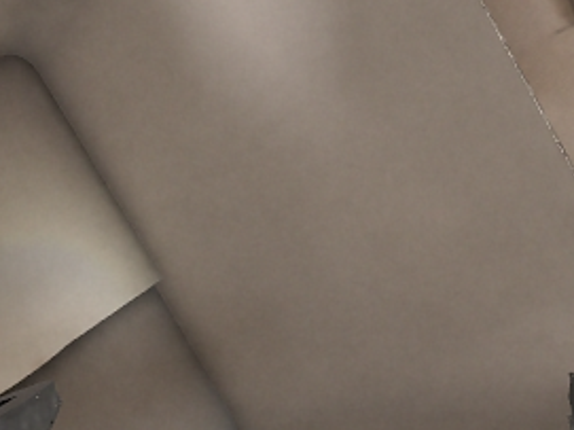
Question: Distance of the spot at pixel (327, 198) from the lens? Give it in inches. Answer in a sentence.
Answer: In camera coordinates, the spot at pixel (327, 198) has a depth of 10.2 in.

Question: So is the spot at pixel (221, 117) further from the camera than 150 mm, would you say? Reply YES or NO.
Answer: YES

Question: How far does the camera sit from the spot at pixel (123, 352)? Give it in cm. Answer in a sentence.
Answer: Relative to the camera, the spot at pixel (123, 352) sits at a depth of 33.6 cm.

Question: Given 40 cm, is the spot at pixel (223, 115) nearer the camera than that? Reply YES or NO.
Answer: YES

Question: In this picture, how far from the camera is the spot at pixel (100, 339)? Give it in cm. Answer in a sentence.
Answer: In camera coordinates, the spot at pixel (100, 339) has a depth of 33.3 cm.

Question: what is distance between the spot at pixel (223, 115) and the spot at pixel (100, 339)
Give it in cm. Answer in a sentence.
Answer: The real-world distance between the spot at pixel (223, 115) and the spot at pixel (100, 339) is approximately 12.4 cm.

